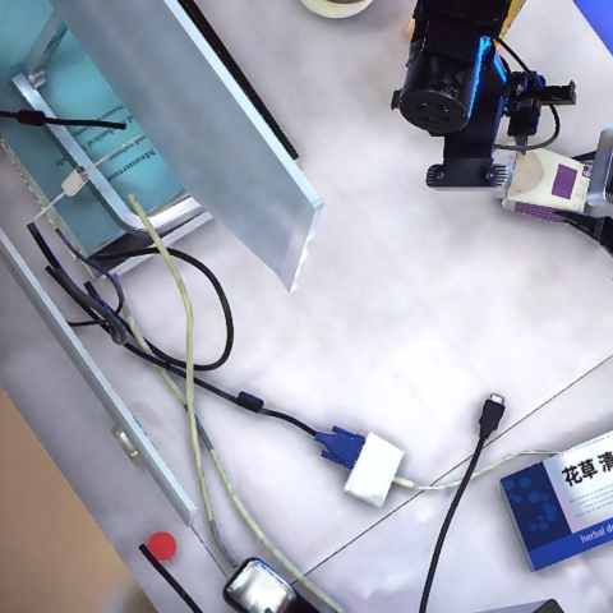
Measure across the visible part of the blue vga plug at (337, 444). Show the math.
Actual span ~ 4.3 cm
Opposite edges: (316, 434), (358, 455)
Apparent span = sqrt((358 - 316)**2 + (455 - 434)**2) = 47 px
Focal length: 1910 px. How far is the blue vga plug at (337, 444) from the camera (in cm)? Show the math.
Depth = focal length * actual span / apparent span = 1910 * 4.3 / 47 = 174.7 cm
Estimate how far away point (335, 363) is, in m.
1.784
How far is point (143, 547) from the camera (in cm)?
159.5
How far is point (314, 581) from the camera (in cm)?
174.3
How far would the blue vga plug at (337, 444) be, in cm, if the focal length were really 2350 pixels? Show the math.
Depth = focal length * actual span / apparent span = 2350 * 4.3 / 47 = 215.0 cm
